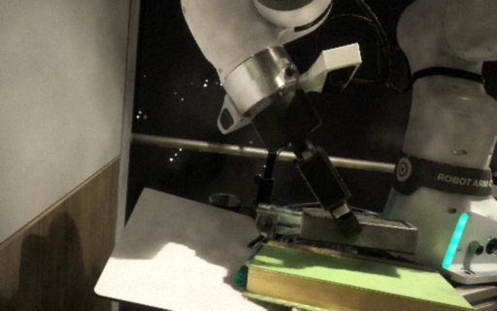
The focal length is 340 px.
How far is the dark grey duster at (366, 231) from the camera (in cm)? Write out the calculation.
Physical size ≈ 12.6 cm
Opposite edges: (301, 223), (418, 238)
Size in the image = √((418 - 301)² + (238 - 223)²) = 118 px
Distance from the camera = focal length × physical size / size in the image = 340 × 12.6 / 118 = 36.3 cm
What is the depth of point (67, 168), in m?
0.647
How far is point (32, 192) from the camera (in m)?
0.523
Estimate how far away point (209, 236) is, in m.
0.473
